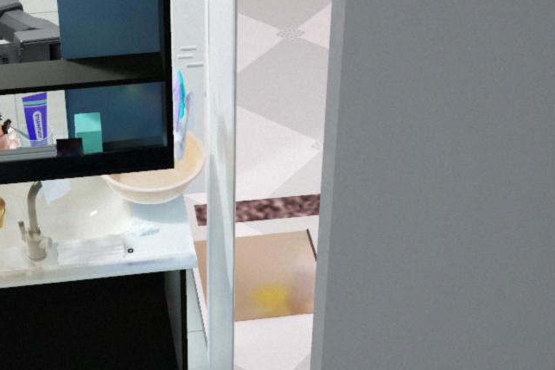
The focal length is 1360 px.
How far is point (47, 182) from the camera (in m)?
3.407
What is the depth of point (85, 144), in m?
3.279
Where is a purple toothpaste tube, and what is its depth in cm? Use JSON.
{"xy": [34, 111], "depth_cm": 319.4}
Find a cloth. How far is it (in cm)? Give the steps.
Position in the image: (67, 251)
Edge pixels: (58, 252), (123, 245)
Span in pixels = √((123 − 58)² + (252 − 245)²) = 65 px
Real span ≈ 17.1 cm
Distance from the camera = focal length × real span ÷ span in pixels = 1360 × 17.1 ÷ 65 = 357.8 cm
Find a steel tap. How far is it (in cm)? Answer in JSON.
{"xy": [35, 238], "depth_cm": 346.3}
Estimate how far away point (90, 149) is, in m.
3.294
